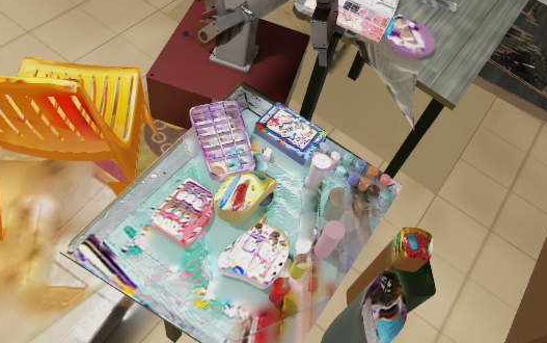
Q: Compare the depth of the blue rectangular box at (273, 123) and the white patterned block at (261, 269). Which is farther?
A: The blue rectangular box
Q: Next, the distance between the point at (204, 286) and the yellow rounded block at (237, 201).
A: 0.23 meters
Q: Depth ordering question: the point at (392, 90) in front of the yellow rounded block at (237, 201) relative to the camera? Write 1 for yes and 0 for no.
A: 0
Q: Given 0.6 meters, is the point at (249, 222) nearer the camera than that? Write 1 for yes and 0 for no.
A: 0
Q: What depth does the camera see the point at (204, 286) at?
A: 1.13 meters
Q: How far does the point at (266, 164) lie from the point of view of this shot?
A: 1.37 meters
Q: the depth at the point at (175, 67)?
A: 1.92 meters
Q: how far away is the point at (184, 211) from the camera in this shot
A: 1.20 meters
